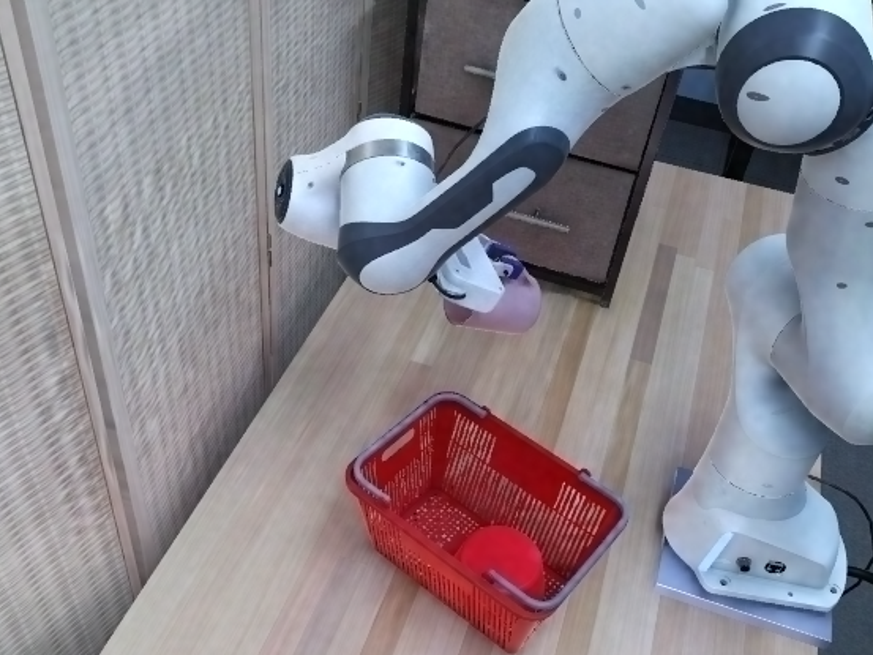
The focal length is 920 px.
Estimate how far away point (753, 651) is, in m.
1.067
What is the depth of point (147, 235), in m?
0.911
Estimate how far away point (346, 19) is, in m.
1.364
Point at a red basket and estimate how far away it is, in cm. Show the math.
Position in the image: (524, 469)
Edges: (383, 434), (577, 585)
Size in pixels = √((577 − 383)² + (585 − 434)²) = 246 px
Physical size ≈ 27.7 cm
Depth = focal length × physical size ÷ size in pixels = 920 × 27.7 ÷ 246 = 103.6 cm
